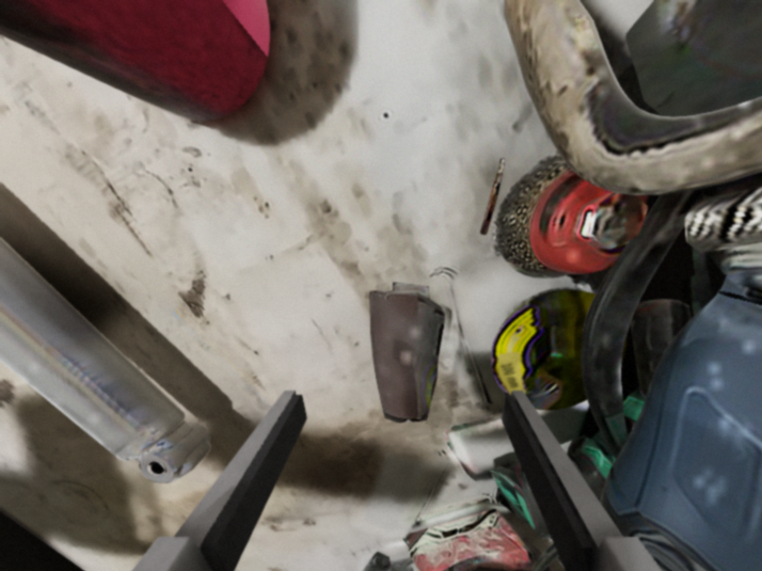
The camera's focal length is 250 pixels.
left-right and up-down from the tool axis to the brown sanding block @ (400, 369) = left by 0.4 cm, then down by 4.1 cm
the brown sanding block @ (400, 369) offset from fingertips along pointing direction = 7.8 cm
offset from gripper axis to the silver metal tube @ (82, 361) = left by 19.5 cm, then down by 1.6 cm
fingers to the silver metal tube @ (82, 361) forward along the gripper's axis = 5.2 cm
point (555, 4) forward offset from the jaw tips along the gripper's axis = 6.0 cm
